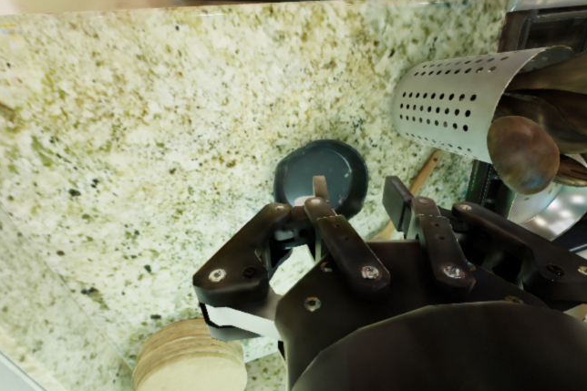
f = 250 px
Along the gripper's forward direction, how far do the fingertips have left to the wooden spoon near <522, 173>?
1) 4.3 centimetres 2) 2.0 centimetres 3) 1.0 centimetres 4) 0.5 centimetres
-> 1) 4.3 centimetres
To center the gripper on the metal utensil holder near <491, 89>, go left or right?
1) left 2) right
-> 2) right
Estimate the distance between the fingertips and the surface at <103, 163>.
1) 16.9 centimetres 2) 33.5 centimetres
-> 2) 33.5 centimetres
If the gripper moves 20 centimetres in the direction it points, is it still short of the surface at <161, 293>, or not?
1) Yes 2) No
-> 2) No
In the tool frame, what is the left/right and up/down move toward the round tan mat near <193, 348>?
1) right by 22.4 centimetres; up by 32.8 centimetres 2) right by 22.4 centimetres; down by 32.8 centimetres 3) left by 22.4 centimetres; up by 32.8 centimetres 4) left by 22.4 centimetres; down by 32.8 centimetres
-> 4) left by 22.4 centimetres; down by 32.8 centimetres
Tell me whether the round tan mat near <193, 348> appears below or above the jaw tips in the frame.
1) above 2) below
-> 2) below
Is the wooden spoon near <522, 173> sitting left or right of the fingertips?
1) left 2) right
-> 2) right
